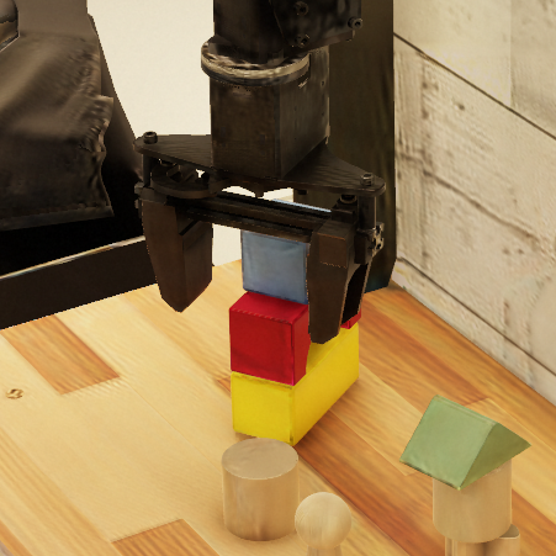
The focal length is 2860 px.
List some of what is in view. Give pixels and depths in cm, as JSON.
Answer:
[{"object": "green triangular block", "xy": [437, 453], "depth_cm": 102.4}, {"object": "wooden cylinder", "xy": [264, 503], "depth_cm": 107.9}, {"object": "red arch block", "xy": [264, 332], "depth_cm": 112.7}]

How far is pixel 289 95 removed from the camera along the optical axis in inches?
40.80

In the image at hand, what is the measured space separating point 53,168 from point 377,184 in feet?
1.118

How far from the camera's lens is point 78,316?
1.245 meters

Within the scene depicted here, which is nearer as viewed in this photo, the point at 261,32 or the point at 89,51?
the point at 261,32

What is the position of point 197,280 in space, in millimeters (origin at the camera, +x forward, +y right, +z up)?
(1091, -31, -1)

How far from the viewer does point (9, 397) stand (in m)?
1.187

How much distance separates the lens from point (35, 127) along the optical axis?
137.2 cm

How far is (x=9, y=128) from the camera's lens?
1.372 m

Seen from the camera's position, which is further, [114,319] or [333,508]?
[114,319]

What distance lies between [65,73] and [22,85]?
0.033 m

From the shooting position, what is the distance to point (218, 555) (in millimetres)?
1081

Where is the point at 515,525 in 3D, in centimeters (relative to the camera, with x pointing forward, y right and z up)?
(109.3, 9.1, -9.4)

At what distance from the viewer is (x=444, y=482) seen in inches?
40.05

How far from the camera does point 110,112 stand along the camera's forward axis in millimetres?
1401

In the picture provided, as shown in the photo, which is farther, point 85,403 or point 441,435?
point 85,403

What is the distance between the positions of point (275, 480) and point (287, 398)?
66mm

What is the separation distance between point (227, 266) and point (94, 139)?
0.411 feet
